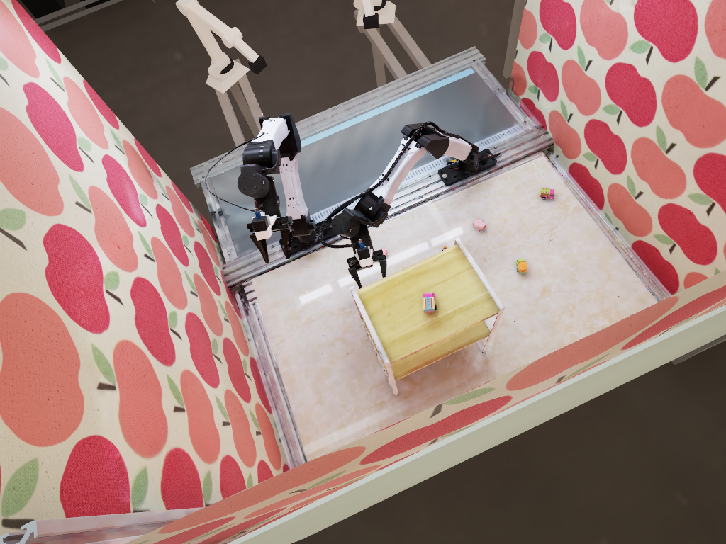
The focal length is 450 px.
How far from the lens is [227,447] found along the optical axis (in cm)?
95.1

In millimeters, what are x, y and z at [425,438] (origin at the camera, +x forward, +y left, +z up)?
(529, -72, -195)

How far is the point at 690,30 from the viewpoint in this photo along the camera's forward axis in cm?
93.9

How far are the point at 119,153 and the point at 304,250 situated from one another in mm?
641

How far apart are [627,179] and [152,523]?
1.408 m

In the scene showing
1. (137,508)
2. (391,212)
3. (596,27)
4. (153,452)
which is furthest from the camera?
(391,212)

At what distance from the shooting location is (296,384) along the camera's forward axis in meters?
1.364

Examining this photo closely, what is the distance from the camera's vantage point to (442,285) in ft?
3.521

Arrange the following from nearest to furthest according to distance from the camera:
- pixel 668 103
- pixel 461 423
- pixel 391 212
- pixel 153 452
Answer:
pixel 461 423, pixel 153 452, pixel 668 103, pixel 391 212

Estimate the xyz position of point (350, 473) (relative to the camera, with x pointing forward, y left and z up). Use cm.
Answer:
(56.8, 1.6, -25.2)

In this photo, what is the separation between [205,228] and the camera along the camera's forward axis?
1609 millimetres

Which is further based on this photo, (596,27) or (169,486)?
(596,27)

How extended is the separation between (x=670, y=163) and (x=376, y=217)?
757 millimetres

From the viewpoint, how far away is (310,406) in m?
1.330

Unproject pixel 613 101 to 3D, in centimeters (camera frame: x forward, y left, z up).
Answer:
(124.2, -68.6, 46.7)

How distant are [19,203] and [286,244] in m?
0.561

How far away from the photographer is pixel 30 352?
521mm

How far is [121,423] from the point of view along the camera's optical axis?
632 millimetres

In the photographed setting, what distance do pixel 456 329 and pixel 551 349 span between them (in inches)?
17.35

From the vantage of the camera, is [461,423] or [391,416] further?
[391,416]

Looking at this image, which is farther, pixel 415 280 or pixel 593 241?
pixel 593 241

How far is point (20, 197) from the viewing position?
24.61 inches

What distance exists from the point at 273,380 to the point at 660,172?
1245mm
